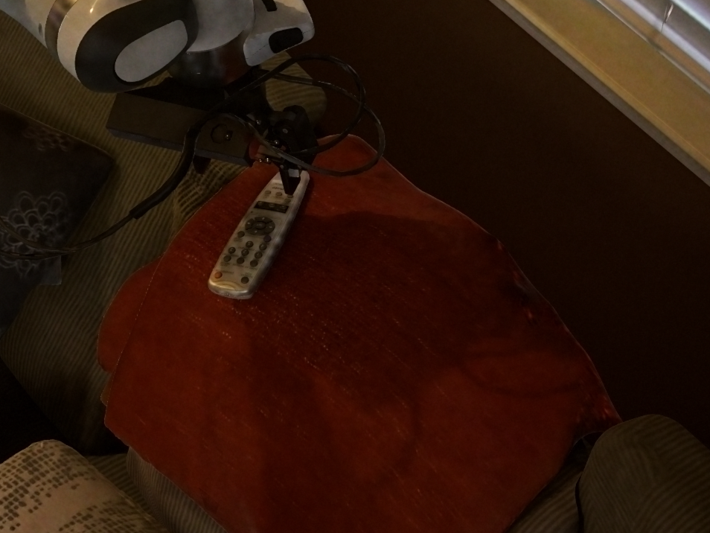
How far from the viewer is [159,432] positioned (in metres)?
2.22

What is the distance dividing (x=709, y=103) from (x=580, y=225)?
29.5 centimetres

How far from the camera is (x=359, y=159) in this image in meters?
2.26

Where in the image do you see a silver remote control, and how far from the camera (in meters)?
(238, 269), 2.130 meters

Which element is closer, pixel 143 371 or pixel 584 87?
pixel 143 371

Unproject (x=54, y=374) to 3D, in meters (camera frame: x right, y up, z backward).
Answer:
(-0.323, -0.116, -2.486)

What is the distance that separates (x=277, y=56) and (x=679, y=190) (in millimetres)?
426

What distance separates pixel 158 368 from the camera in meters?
2.21

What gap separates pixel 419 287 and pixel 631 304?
17.52 inches

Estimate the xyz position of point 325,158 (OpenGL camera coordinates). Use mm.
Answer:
(-29, 105, -2248)

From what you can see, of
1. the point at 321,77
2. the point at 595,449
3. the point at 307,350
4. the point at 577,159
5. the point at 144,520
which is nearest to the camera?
the point at 595,449

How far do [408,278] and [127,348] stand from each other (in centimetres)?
29.7

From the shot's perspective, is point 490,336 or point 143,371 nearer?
point 490,336

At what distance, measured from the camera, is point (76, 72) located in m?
1.87

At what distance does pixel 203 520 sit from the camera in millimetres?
2251

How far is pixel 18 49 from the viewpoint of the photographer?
244.0 cm

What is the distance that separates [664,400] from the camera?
2.52 metres

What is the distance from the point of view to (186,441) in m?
2.20
